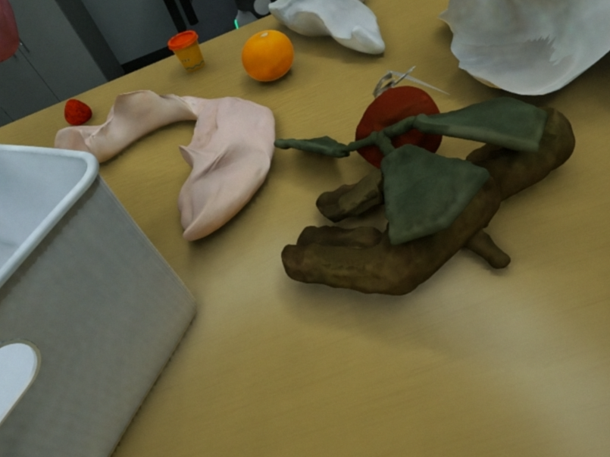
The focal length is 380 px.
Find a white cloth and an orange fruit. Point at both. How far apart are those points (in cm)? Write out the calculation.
White cloth: at (305, 8), depth ≈ 53.8 cm
Orange fruit: at (269, 61), depth ≈ 50.2 cm
Gap across the image ≈ 10.3 cm
Depth gap = 53.8 − 50.2 = 3.6 cm
Distance = √(gap across the image² + depth gap²) = √(10.3² + 3.6²) = 10.9 cm
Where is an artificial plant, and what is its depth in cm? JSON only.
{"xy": [408, 142], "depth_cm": 30.2}
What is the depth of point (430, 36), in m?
0.493
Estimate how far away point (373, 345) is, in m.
0.249
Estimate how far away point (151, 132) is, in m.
0.552
